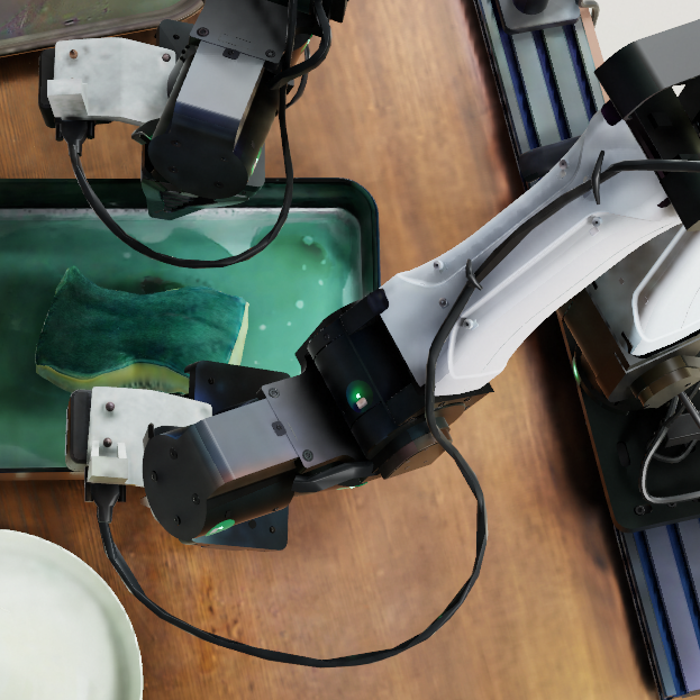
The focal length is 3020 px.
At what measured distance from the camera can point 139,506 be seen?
1.79 meters

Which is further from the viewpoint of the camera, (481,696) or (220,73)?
(481,696)

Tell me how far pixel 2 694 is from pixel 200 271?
0.933 feet

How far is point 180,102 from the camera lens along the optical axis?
1.60 m

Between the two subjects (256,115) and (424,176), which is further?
(424,176)

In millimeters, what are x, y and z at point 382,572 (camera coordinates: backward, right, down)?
(-1788, 19, 132)

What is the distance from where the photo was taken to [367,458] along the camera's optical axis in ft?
5.08

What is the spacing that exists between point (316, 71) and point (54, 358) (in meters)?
0.25

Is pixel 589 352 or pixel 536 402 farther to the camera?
pixel 536 402

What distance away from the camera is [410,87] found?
6.191ft

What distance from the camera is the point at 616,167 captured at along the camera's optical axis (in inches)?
55.53

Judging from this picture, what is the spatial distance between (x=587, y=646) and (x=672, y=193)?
0.45 m

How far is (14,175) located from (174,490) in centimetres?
36.7

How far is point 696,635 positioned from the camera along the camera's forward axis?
1.77 metres

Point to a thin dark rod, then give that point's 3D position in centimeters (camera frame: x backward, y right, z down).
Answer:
[578,1], at (-187.2, 14.2, -21.6)

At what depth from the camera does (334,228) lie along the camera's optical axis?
184.6 centimetres

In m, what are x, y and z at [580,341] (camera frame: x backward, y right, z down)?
(-1.689, 0.129, -0.005)

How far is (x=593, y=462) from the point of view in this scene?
1.82m
